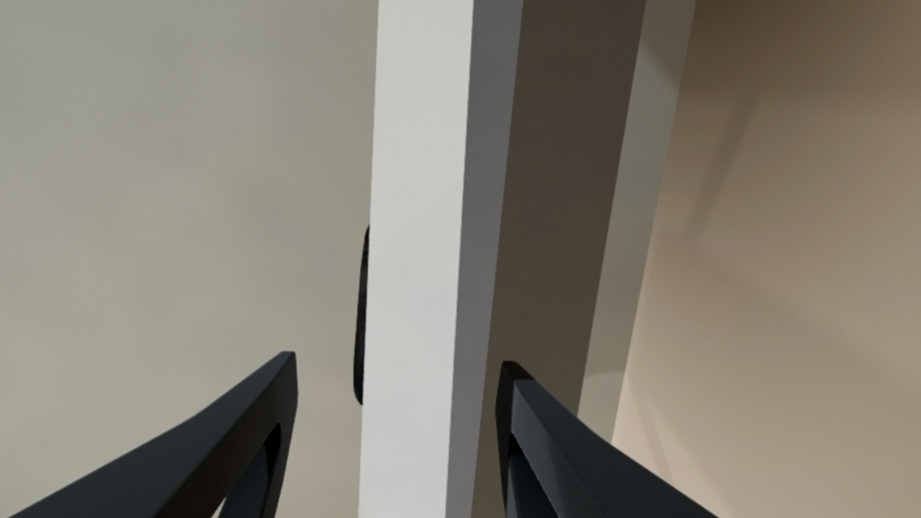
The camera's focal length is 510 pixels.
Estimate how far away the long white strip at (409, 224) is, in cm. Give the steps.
Actual size: about 1.6 cm
Edges: (370, 222), (460, 227)
Apparent size = sqrt((460 - 370)^2 + (227 - 222)^2) = 90 px
Distance = focal length * actual size / apparent size = 510 * 1.6 / 90 = 9.1 cm
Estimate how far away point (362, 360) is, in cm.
61.8
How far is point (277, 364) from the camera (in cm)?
9.9
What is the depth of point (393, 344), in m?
0.10
